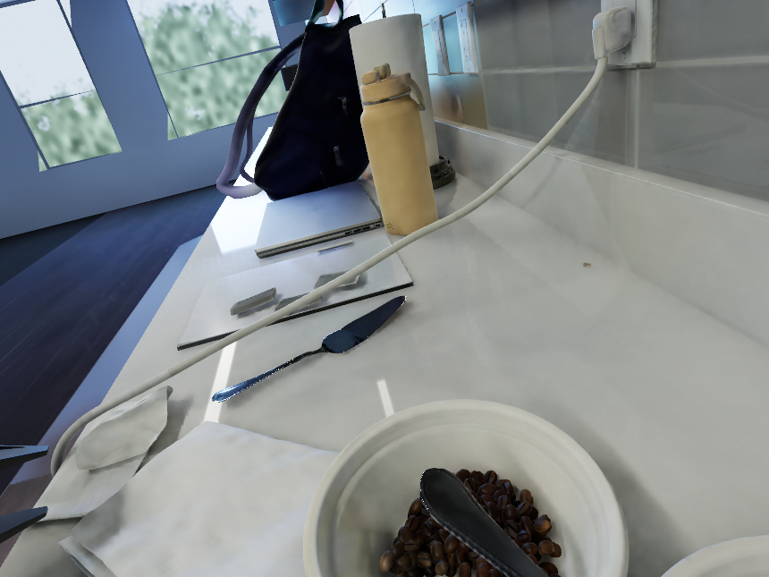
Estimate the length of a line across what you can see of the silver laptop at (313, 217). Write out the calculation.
Real span ≈ 22.6 cm
Edges: (259, 232), (371, 202)
Apparent span = √((371 − 259)² + (232 − 202)²) = 116 px
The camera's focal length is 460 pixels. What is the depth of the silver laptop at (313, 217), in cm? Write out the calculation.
Distance = focal length × real span / apparent span = 460 × 22.6 / 116 = 89.6 cm
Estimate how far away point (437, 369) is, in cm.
42.1
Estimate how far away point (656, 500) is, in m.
0.267
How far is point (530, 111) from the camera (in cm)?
67.0
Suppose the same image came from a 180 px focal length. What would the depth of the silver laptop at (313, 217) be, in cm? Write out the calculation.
Distance = focal length × real span / apparent span = 180 × 22.6 / 116 = 35.1 cm
